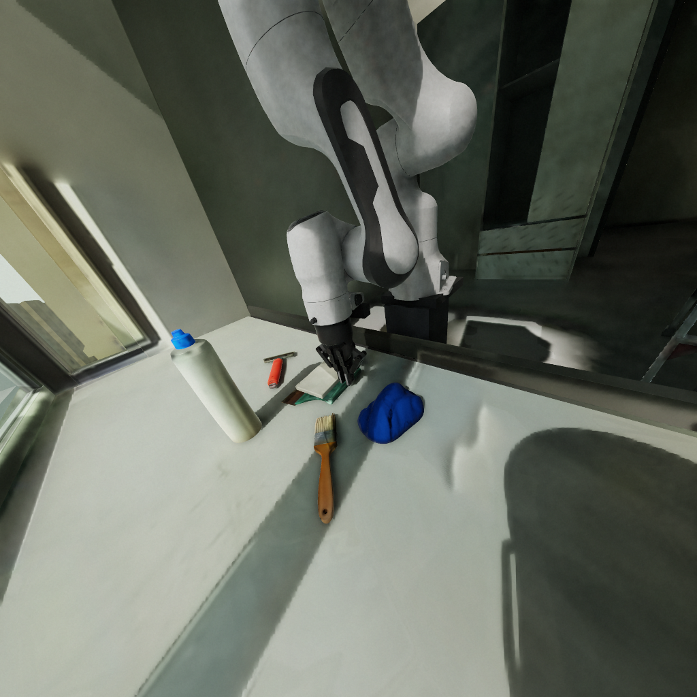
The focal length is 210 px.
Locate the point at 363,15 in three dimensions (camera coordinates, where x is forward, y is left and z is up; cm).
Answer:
(30.9, -2.2, 48.7)

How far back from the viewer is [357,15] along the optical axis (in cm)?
31.0

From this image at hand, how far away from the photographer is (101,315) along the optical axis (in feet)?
2.720

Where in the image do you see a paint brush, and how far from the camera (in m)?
(329, 443), 0.375 m

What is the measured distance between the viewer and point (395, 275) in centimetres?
32.1

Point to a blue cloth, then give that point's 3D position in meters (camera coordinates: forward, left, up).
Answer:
(401,409), at (0.373, -0.093, -0.107)

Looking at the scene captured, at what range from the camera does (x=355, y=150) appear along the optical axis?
0.836ft

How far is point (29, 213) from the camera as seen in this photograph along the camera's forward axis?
2.212 ft

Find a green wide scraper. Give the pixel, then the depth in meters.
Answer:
(296,397), 0.510 meters

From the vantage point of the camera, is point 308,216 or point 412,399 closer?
point 308,216

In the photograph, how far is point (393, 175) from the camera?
0.481 metres

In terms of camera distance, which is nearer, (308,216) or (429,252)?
(308,216)

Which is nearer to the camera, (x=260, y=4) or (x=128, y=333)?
(x=260, y=4)

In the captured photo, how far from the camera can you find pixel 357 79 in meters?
0.374

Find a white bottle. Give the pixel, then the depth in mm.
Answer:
(242, 423), 410 mm

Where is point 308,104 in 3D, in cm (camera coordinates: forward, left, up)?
(24.3, 4.7, 28.1)

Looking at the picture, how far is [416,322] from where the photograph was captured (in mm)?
596

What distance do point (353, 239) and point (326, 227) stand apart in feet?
0.155

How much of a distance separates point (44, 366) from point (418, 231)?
1325 mm

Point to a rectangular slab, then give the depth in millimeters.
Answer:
(314, 380), 530 millimeters

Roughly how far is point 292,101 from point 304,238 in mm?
144

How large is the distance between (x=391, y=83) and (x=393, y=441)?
0.611 meters
